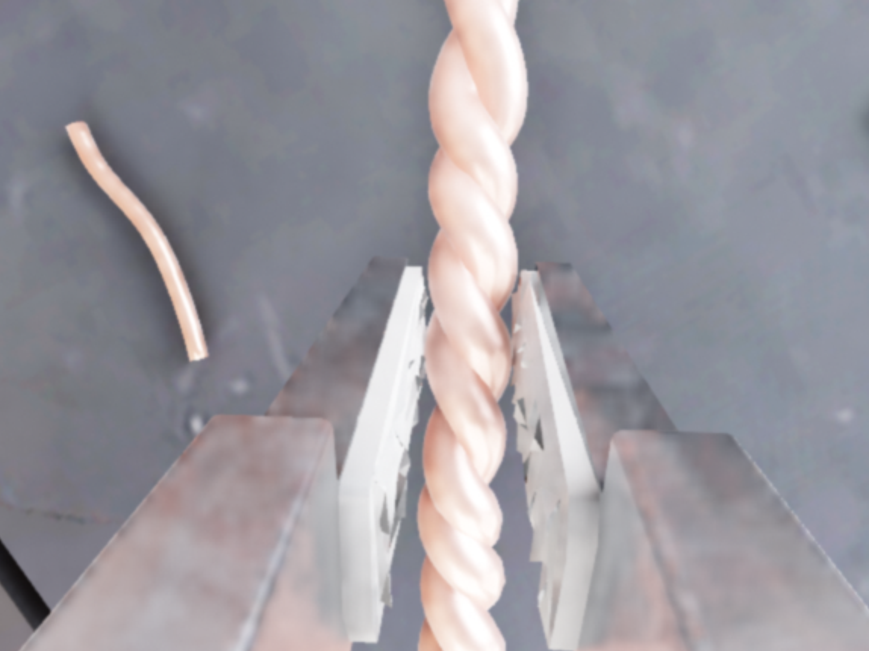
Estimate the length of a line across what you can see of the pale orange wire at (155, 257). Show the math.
Real size ≈ 5.3 cm
Edges: (82, 122), (208, 355)
Apparent size = sqrt((208 - 82)^2 + (355 - 122)^2) = 265 px
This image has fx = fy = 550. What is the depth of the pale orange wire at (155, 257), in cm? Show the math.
Depth = focal length * real size / apparent size = 550 * 5.3 / 265 = 11.0 cm
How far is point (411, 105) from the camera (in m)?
0.11
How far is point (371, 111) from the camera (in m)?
0.11
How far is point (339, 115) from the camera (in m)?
0.11
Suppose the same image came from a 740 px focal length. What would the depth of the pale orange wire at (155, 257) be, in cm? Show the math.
Depth = focal length * real size / apparent size = 740 * 5.3 / 265 = 14.8 cm
